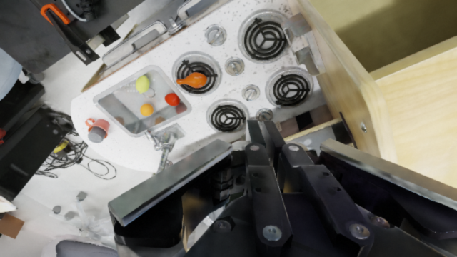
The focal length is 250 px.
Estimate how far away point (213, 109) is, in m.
0.750
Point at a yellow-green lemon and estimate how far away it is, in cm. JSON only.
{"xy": [143, 85], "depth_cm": 74.1}
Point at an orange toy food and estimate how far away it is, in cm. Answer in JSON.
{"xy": [201, 80], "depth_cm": 64.1}
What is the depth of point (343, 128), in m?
0.405
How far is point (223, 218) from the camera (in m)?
0.086
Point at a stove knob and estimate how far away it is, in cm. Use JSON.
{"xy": [217, 36], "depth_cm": 58.8}
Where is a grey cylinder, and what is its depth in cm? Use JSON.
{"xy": [97, 136], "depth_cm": 74.6}
